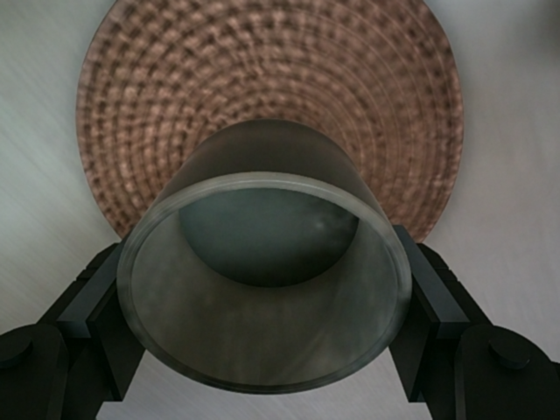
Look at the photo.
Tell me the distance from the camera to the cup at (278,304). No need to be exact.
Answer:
~0.10 metres.
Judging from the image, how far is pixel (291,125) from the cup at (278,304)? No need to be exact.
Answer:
~0.05 metres.
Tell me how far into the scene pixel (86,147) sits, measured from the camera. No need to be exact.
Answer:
~0.13 metres.
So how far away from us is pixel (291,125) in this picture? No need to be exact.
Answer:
~0.08 metres.
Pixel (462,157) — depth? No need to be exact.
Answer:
~0.14 metres.
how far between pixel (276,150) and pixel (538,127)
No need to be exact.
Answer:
~0.13 metres.
